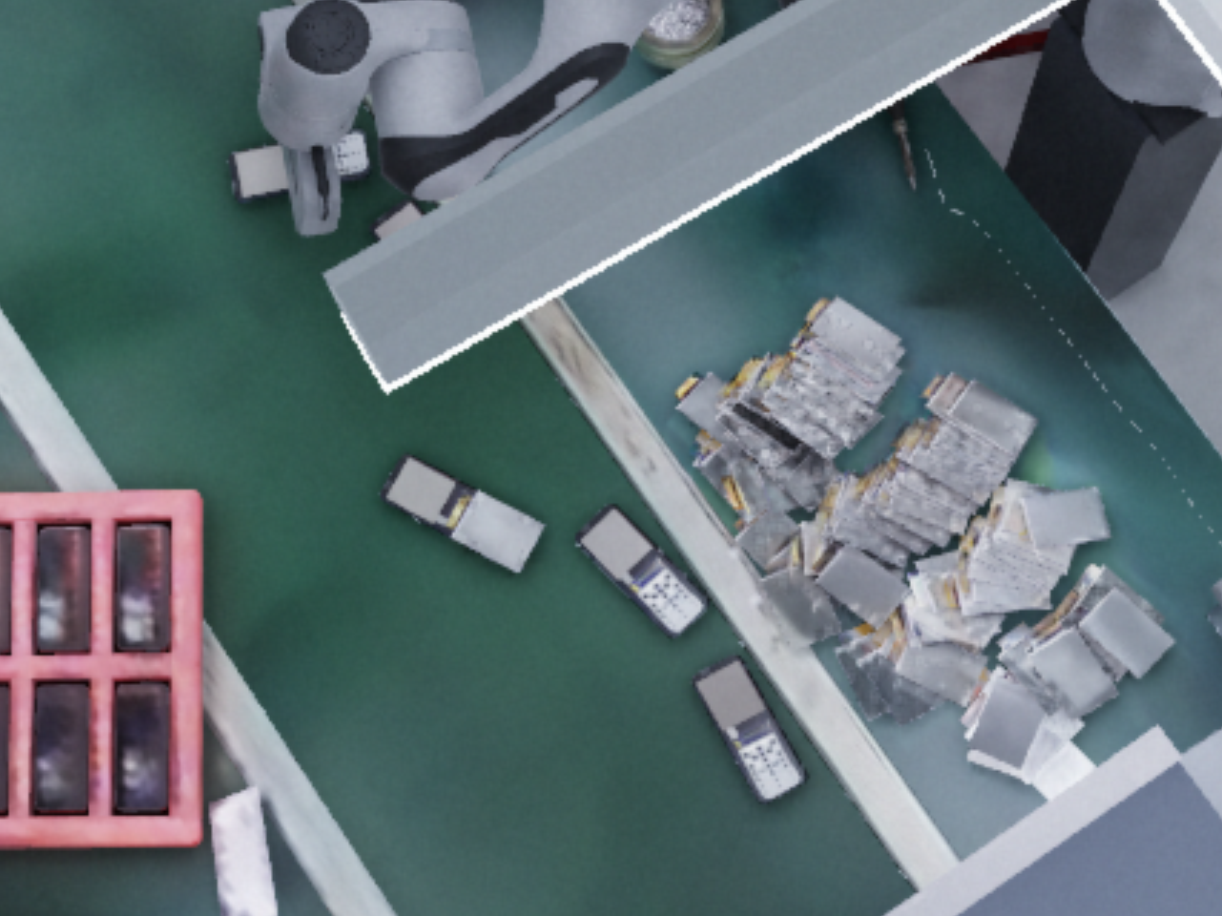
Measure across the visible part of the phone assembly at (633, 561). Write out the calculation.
Physical size ≈ 13.0 cm
Endpoints: (592, 518), (692, 623)
Size in the image = √((692 - 592)² + (623 - 518)²) = 145 px
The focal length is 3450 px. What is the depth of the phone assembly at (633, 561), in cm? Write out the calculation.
Depth = focal length · physical size / size in the image = 3450 · 13.0 / 145 = 309.3 cm
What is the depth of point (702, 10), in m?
3.198
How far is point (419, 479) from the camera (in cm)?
314.8
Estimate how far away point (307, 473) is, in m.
3.172
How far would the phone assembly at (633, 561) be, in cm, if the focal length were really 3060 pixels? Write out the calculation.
Depth = focal length · physical size / size in the image = 3060 · 13.0 / 145 = 274.3 cm
